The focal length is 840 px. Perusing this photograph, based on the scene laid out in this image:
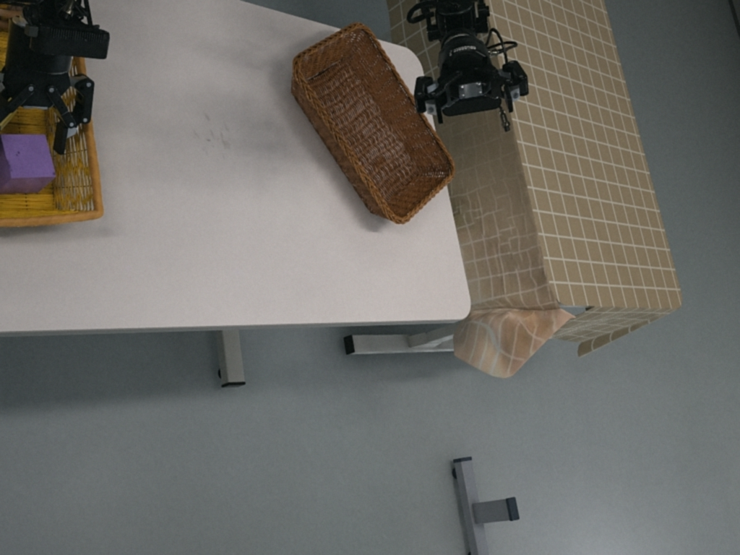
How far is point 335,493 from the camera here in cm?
225.3

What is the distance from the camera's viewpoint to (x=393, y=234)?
157.2cm

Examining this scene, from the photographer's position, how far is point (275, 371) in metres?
2.237

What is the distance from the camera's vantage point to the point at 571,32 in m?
2.293

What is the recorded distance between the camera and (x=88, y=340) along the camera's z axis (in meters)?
1.911

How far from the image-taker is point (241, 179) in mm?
1365

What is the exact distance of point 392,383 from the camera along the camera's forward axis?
251.1cm

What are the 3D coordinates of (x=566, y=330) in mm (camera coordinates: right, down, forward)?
(498, 135, 2140)

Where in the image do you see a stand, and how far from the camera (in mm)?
[470,503], 2509 mm

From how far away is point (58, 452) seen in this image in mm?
1793

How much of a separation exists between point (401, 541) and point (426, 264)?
1069mm

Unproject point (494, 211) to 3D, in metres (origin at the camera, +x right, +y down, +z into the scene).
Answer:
(0.291, -0.154, 1.967)

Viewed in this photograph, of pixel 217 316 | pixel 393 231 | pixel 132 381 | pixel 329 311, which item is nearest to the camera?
pixel 217 316

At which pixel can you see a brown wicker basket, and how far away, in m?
(384, 175), 1.592 m

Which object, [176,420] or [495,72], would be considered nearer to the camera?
[495,72]

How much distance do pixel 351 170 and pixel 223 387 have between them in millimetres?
822

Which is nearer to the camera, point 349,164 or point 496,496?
point 349,164

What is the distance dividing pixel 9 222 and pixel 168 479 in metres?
1.074

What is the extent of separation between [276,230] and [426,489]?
1339 mm
